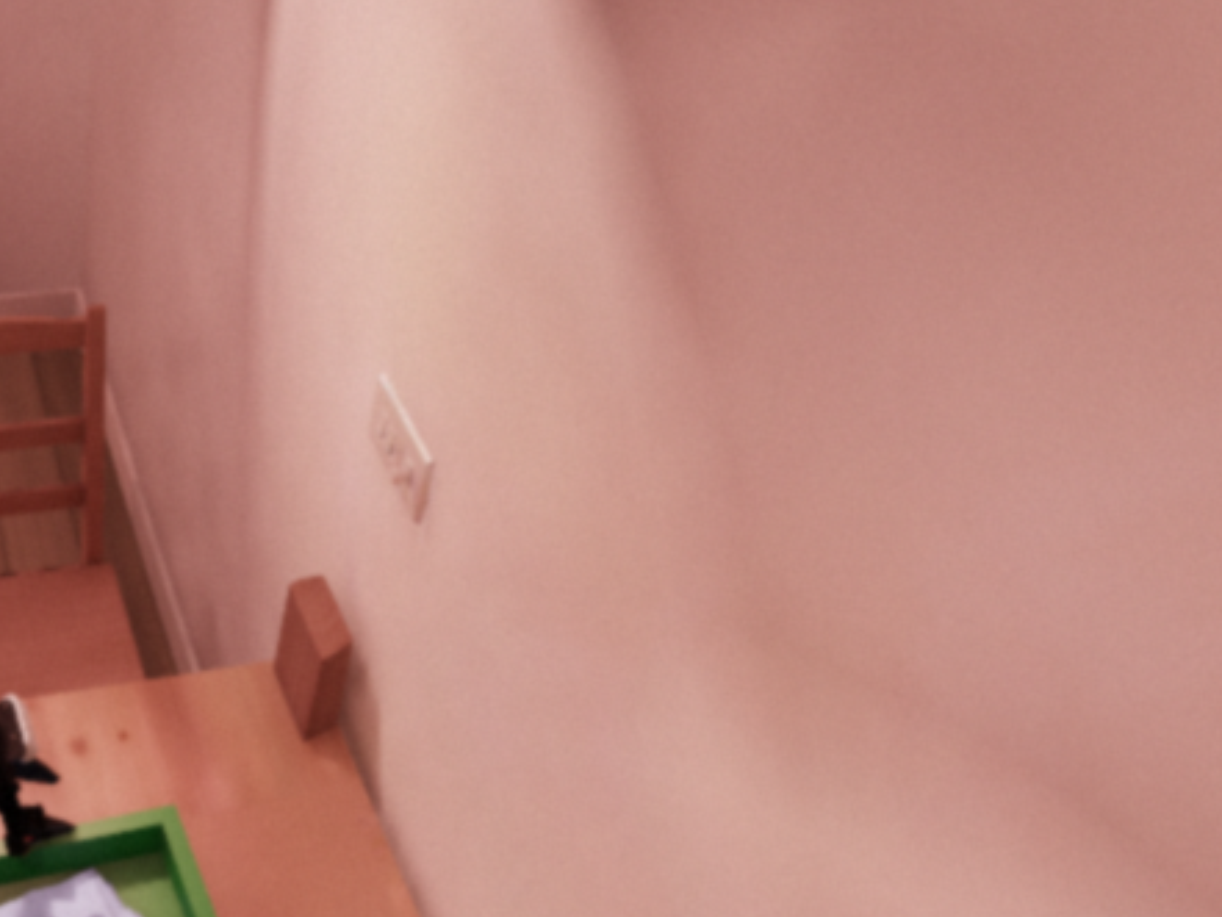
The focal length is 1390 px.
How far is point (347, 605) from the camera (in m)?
1.682
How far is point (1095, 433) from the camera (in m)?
0.617
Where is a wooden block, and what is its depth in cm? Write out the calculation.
Location: (314, 633)
Endpoints: (298, 728), (327, 584)
Span in the image = √((327 - 298)² + (728 - 584)²) = 147 px
Physical span ≈ 18.6 cm
Distance = focal length × physical span / span in the image = 1390 × 18.6 / 147 = 175.9 cm
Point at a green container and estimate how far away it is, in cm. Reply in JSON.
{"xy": [156, 865], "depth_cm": 149.8}
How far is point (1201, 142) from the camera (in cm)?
53.7
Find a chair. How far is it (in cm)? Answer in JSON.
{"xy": [31, 638], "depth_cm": 209.9}
